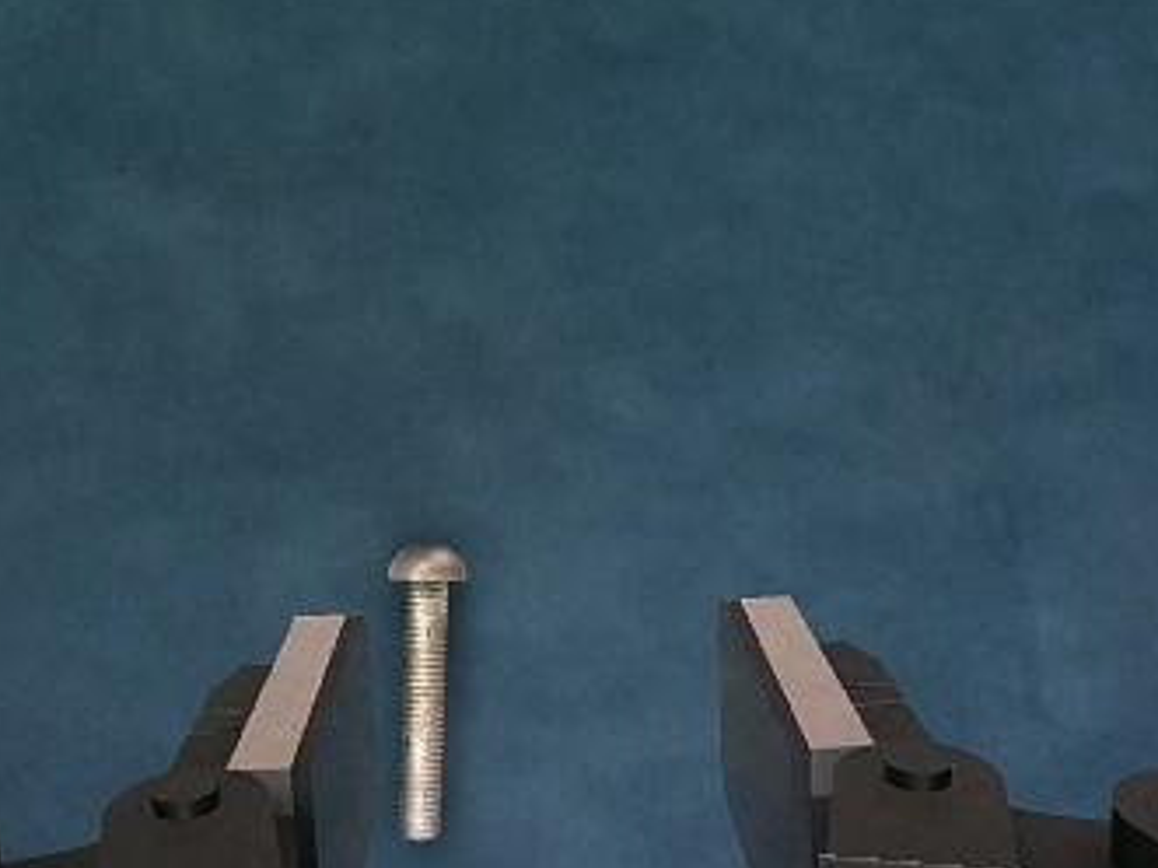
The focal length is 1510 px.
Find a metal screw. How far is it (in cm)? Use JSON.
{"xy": [428, 645], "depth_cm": 28.4}
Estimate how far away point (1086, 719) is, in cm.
28.7
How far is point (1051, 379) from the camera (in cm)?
30.1
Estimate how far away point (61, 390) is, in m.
0.308
